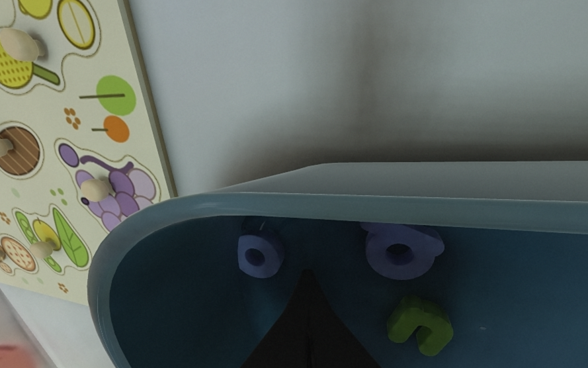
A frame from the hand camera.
Which object has the greater depth, the spot at (530, 251) or the wooden puzzle board at pixel (114, 109)? Tell me briefly.
=> The wooden puzzle board at pixel (114, 109) is further away.
between the spot at (216, 363) and the spot at (538, 270) which is further from camera
Tell me briefly.
=> The spot at (216, 363) lies farther out.
Range to the spot at (244, 233), in millimetres? Tell me briefly.
=> Looks like 105 millimetres.
Depth reading at the spot at (202, 115), in millimetres? Tell me briefly.
=> Somewhere near 99 millimetres.
